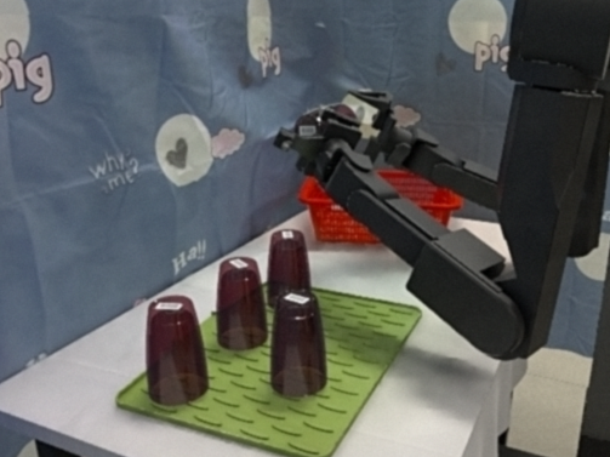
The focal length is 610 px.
depth at the glass seen at (297,348) (m) ... 0.766
the glass seen at (297,348) span (m) ... 0.138
the purple drinking glass seen at (181,354) aperture needed (m) ... 0.071
the glass seen at (297,348) width (m) ... 0.070
the purple drinking glass seen at (181,354) depth from viewpoint (m) ... 0.749
